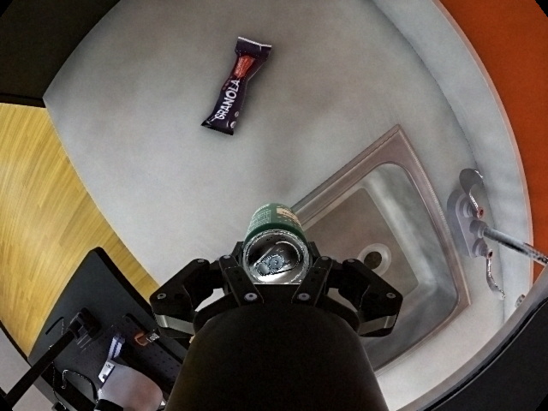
What's the as-the-crow-flies distance from the purple snack bar located at column 256, row 52 to the faucet handle located at column 468, row 176 in cm? A rough figure will do.

34 centimeters.

Is the gap between the camera and the faucet handle located at column 468, row 176 smaller than 11 centimeters? (yes/no)

No.

For this image, is the purple snack bar located at column 256, row 52 less than 40 centimeters away from the camera? (yes/no)

Yes.

The surface at column 108, row 159 farther than the surface at column 246, row 78 by in cm? A rough figure will do.

4 centimeters.

Which is farther away in this picture, the surface at column 298, row 320 or the faucet spout located at column 498, row 236?

The faucet spout located at column 498, row 236.

Camera-to-surface at column 331, row 178 range in cm? A rough figure will do.

32 centimeters.

What's the range from the camera to the surface at column 495, row 210 in cm? A rough figure will do.

31 centimeters.

